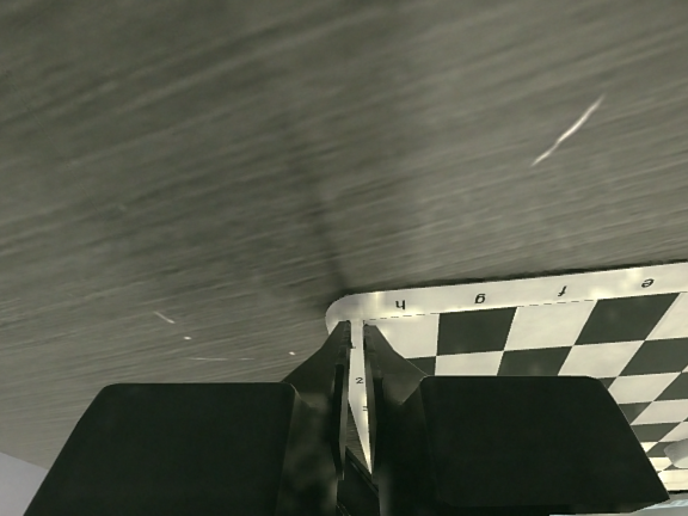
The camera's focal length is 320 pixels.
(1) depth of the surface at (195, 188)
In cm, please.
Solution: 11.6
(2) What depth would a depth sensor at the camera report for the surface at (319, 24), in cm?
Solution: 8.4
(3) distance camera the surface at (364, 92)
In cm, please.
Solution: 9.3
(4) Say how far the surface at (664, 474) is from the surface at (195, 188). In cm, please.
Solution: 47.2
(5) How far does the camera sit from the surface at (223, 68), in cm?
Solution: 9.1
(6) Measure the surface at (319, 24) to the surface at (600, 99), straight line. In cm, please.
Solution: 8.5
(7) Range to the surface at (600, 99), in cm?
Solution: 9.1
